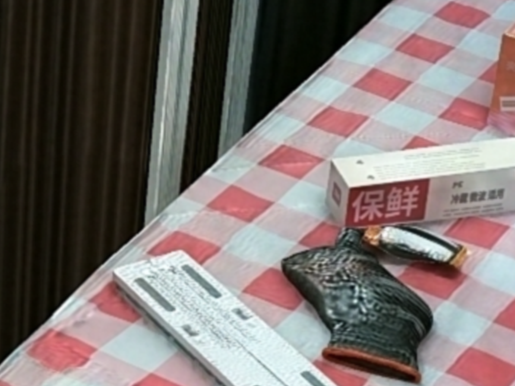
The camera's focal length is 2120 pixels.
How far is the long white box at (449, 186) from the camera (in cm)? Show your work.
True size: about 5.8 cm
Endpoints: (445, 144), (453, 219)
Size in the image = sqrt((453 - 445)^2 + (219 - 144)^2) = 75 px
Distance from the camera = focal length * true size / size in the image = 2120 * 5.8 / 75 = 163.9 cm
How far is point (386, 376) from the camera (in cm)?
142.8
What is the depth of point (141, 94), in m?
1.757
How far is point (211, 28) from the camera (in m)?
2.121
